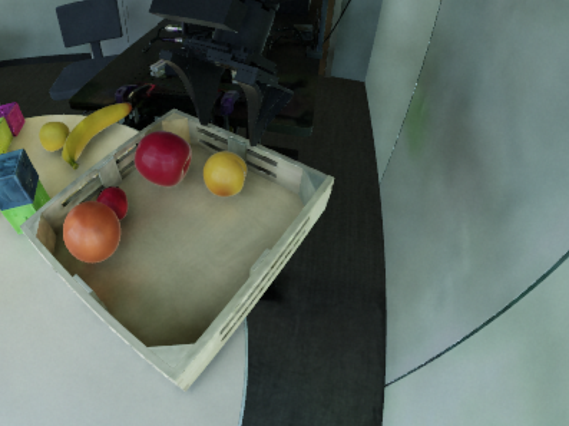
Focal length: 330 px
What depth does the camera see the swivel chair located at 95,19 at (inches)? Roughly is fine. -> 60 in
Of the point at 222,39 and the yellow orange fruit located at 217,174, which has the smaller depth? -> the point at 222,39
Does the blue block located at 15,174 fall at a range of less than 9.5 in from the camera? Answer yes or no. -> no
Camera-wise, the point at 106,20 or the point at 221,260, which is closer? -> the point at 221,260
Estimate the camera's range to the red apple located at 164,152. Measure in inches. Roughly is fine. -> 16 in
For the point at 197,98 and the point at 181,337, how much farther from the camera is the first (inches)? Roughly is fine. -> 2 in
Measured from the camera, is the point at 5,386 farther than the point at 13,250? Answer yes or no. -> no
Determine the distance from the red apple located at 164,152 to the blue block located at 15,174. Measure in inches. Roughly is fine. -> 8 in
